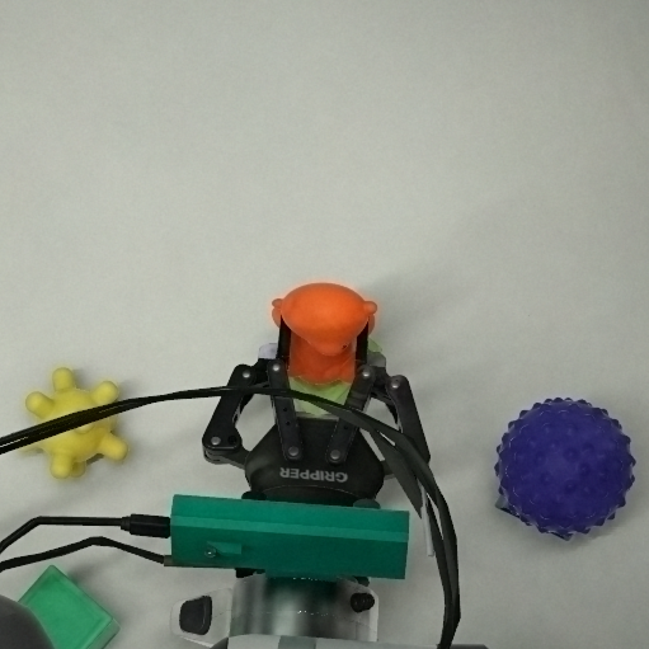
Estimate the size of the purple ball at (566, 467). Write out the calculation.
Real size: about 8.2 cm
Endpoints: (501, 439), (626, 494)
Size in pixels = sqrt((626 - 501)^2 + (494 - 439)^2) = 137 px
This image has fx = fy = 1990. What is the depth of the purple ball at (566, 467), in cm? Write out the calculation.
Depth = focal length * real size / size in pixels = 1990 * 8.2 / 137 = 119.1 cm
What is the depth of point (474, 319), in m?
1.360
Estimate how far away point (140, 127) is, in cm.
141.0
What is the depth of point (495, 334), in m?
1.356
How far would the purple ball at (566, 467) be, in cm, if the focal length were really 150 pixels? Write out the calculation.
Depth = focal length * real size / size in pixels = 150 * 8.2 / 137 = 9.0 cm
